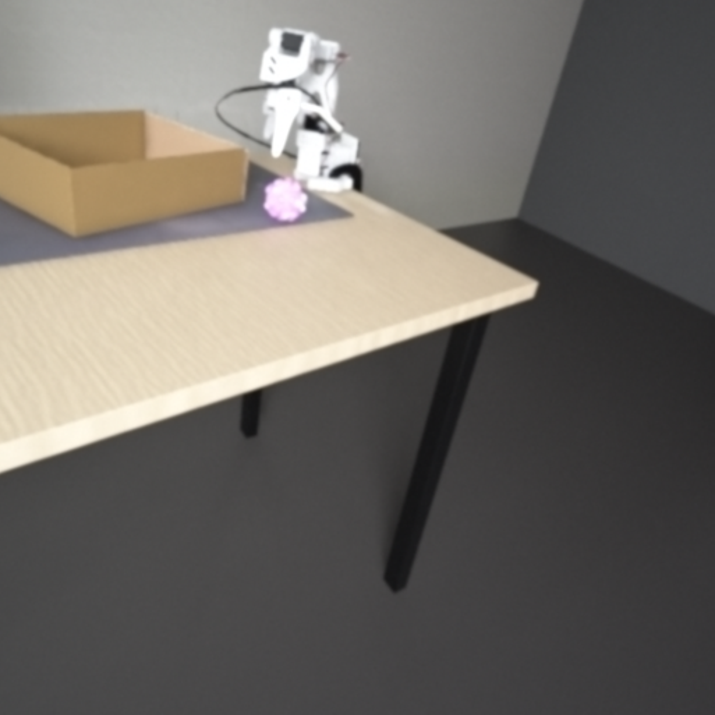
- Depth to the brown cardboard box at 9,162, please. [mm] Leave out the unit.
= 771
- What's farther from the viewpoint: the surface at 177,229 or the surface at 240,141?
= surface at 240,141
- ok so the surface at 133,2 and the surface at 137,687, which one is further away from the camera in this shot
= surface at 133,2
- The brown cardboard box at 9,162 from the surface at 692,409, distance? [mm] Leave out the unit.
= 2185
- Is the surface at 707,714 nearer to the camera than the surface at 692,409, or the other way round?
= surface at 707,714
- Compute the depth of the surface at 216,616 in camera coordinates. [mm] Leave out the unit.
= 1147
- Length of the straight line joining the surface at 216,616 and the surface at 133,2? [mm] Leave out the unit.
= 1767
